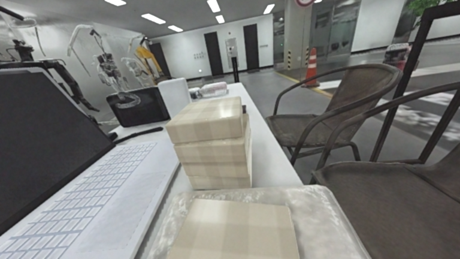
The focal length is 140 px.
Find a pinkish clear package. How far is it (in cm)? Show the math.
Location: (204, 92)
Edges: (199, 92), (226, 87)
Apparent size = √((226 − 199)² + (92 − 87)²) = 27 px
Actual size ≈ 16.1 cm
Distance from the camera = focal length × actual size ÷ apparent size = 140 × 16.1 ÷ 27 = 83.5 cm
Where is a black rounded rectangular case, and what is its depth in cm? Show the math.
Location: (138, 105)
Edges: (134, 89), (141, 125)
Apparent size = √((141 − 134)² + (125 − 89)²) = 37 px
Actual size ≈ 13.8 cm
Distance from the camera = focal length × actual size ÷ apparent size = 140 × 13.8 ÷ 37 = 52.2 cm
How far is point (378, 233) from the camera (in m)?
0.35
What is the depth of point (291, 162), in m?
0.72
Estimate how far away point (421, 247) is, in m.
0.32
